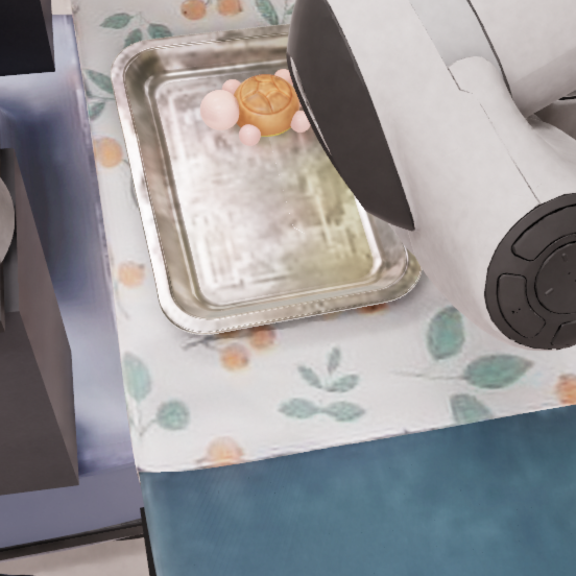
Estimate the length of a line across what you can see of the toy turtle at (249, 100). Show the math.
True size: about 4.7 cm
Edges: (244, 80), (260, 137)
Size in the image = sqrt((260 - 244)^2 + (137 - 80)^2) = 59 px
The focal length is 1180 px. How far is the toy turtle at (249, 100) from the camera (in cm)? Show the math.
Distance = focal length * true size / size in the image = 1180 * 4.7 / 59 = 94.0 cm
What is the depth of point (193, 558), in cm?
72.6
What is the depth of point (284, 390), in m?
0.786
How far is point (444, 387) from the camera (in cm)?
79.4
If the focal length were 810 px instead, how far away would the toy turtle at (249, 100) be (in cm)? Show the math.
Distance = focal length * true size / size in the image = 810 * 4.7 / 59 = 64.5 cm
